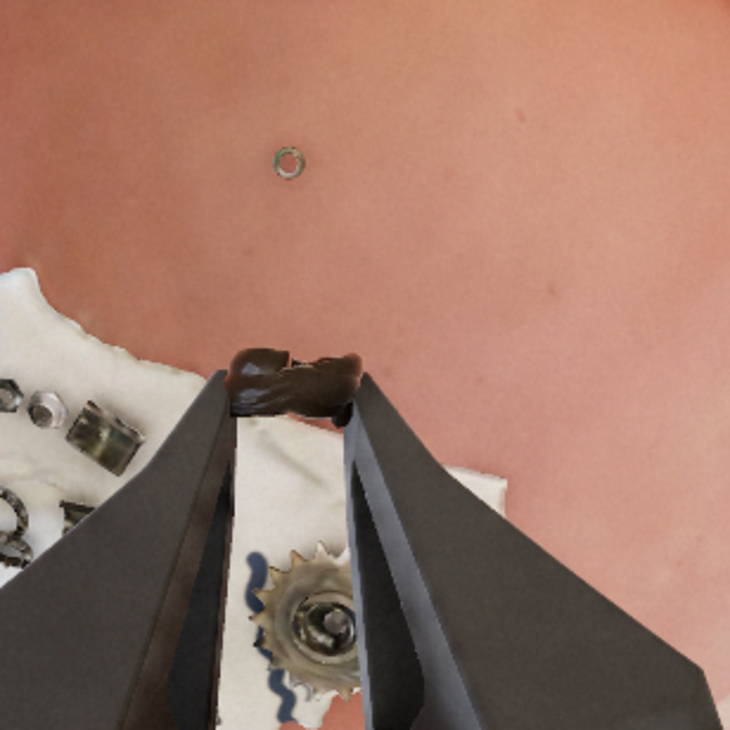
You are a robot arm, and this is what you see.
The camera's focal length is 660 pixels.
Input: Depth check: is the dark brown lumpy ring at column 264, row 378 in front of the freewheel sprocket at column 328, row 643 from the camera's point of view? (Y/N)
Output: Y.
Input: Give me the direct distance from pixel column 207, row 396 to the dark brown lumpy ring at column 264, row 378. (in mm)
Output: The actual distance between pixel column 207, row 396 and the dark brown lumpy ring at column 264, row 378 is close to 9 millimetres.
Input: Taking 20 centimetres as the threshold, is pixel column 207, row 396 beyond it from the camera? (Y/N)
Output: N.
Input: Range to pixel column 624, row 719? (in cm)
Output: Pixel column 624, row 719 lies at roughly 4.2 centimetres from the camera.
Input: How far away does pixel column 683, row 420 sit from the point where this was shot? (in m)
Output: The distance between the lens and pixel column 683, row 420 is 0.307 metres.
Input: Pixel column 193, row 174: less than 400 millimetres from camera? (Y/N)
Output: Y.
